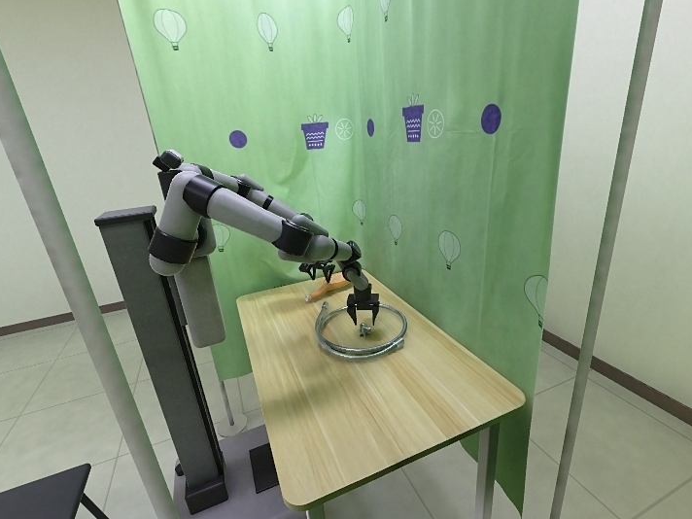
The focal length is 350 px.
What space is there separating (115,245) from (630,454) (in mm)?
2082

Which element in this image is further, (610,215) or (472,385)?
(472,385)

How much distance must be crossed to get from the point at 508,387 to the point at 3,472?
2.302 meters

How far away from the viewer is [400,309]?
4.315 ft

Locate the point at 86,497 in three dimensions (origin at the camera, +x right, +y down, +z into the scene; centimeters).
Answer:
(-84.1, 77.0, 113.5)

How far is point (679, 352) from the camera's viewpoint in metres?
1.556

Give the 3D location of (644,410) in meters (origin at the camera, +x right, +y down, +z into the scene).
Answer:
(1.458, 0.738, 1.667)

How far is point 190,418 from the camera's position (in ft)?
3.641

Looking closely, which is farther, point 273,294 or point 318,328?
point 273,294

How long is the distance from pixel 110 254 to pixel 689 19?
215.2 cm

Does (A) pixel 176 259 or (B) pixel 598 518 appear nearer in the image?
(A) pixel 176 259

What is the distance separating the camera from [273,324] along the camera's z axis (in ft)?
4.255

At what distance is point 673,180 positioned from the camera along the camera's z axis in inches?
57.36

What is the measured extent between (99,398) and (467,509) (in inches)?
82.94

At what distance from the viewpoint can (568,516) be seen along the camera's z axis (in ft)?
4.134

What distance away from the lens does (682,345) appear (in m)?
1.540

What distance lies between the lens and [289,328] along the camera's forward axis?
4.136 ft
